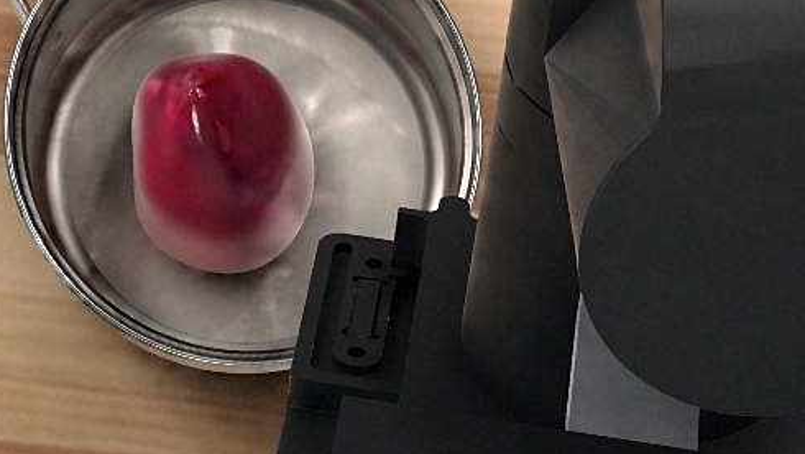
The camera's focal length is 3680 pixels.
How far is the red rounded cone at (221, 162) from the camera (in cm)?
77.7
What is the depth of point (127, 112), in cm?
77.2
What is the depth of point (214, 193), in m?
0.732
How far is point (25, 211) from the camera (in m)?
0.735
